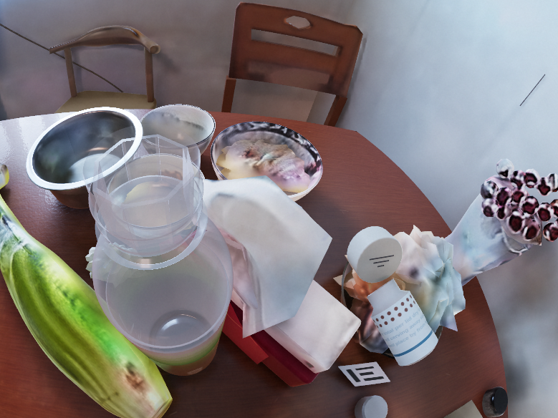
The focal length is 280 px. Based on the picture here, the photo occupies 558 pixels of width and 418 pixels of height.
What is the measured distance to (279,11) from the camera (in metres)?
0.77

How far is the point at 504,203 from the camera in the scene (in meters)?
0.26

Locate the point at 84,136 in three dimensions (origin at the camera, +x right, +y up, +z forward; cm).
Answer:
(-29.7, 11.9, 35.1)

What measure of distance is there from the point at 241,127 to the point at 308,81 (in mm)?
668

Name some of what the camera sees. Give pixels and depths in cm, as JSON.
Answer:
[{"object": "green plastic bottle", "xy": [180, 326], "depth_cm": 9.8}, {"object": "wooden chair", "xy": [305, 68], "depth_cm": 91.8}]

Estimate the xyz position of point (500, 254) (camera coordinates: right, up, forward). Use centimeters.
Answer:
(29.5, -5.2, 29.0)

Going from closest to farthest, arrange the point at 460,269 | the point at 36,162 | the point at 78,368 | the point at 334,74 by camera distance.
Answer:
the point at 78,368 → the point at 36,162 → the point at 460,269 → the point at 334,74

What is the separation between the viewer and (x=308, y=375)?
205mm

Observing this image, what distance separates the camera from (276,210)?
184mm

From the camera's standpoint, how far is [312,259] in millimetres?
184

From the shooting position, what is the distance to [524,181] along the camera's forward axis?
9.83 inches

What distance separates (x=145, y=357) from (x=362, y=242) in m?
0.22

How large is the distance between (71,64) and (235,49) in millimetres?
704

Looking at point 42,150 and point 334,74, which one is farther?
point 334,74

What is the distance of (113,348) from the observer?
16.9 cm

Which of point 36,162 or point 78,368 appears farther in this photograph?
point 36,162

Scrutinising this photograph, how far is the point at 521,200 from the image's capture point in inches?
9.91

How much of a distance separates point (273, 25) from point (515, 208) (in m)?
0.87
